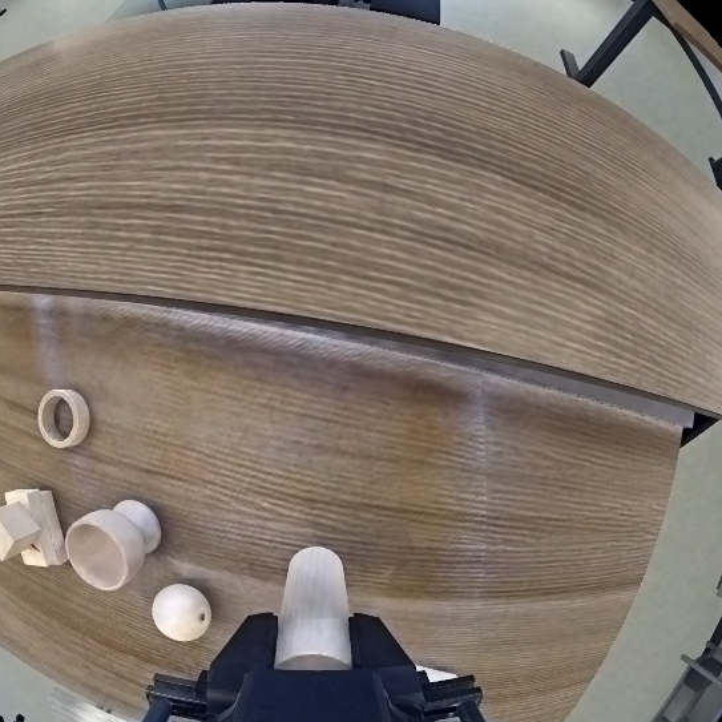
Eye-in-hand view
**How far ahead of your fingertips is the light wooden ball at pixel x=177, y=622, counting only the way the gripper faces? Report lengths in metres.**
0.069 metres

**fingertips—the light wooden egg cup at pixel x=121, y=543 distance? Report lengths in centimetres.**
12.2 centimetres

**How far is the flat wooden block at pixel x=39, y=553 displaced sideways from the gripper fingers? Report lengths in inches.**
8.3 inches to the left

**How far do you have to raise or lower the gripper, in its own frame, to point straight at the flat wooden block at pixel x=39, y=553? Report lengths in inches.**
1.0 inches down

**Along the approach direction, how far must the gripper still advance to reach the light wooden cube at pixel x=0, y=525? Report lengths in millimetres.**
47 millimetres

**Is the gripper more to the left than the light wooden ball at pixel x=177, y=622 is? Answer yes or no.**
no

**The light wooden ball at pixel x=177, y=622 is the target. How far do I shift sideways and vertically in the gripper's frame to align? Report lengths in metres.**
0.089 metres to the left / 0.051 metres down

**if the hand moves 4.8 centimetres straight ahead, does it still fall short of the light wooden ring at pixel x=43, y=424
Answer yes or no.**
yes

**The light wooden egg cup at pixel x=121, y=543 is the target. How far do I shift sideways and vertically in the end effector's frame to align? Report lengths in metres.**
0.110 metres to the left / 0.011 metres up

